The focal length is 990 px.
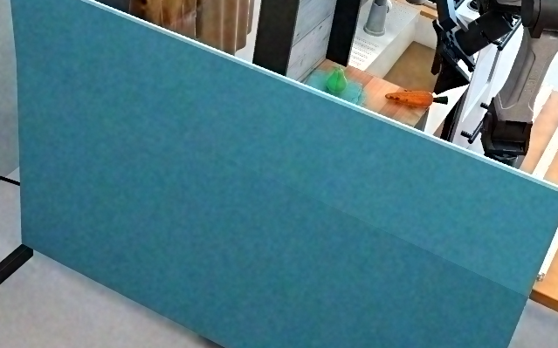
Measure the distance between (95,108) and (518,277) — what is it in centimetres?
84.2

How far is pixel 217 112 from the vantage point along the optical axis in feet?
5.759

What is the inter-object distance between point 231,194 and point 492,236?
49.9 cm

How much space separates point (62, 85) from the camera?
1911 mm

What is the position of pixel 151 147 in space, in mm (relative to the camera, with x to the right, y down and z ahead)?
(-236, -50, 1885)

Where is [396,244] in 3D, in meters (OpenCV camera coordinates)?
(0.202, 0.122, 1.713)

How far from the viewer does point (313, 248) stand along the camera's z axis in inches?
71.54

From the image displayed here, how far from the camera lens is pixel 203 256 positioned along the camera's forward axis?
1.982 m

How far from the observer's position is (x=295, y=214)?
5.883 ft

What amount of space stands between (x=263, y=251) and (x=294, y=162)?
235 millimetres

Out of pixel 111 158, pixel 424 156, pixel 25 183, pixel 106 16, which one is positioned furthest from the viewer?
pixel 25 183

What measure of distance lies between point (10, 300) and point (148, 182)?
469 mm

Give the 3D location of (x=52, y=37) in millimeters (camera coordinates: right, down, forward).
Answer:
(-410, -249, 1846)

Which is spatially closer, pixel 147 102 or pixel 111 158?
pixel 147 102

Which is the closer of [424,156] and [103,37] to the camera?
[424,156]

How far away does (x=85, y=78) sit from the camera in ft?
6.133

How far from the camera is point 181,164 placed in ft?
6.133

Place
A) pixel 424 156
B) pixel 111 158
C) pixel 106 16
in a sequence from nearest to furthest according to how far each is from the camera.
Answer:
pixel 424 156, pixel 106 16, pixel 111 158

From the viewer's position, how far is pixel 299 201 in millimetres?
1771

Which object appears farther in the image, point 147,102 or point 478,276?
point 147,102

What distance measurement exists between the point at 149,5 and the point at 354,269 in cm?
83.0

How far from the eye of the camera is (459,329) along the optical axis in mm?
1747

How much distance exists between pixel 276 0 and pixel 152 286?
73.7cm
